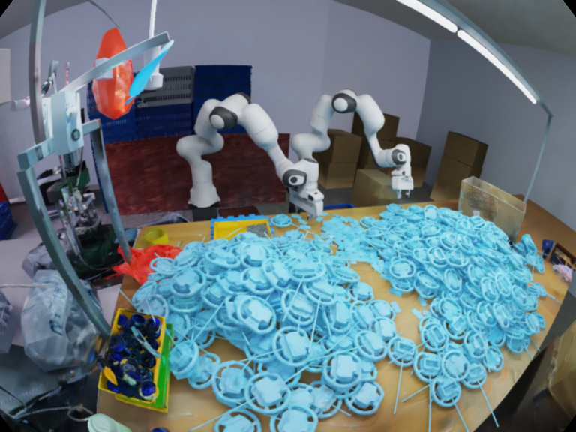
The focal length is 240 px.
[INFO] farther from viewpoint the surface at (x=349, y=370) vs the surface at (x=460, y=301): The surface at (x=460, y=301)
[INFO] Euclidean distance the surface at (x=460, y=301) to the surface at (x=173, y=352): 93 cm
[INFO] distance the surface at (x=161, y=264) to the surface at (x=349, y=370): 66 cm
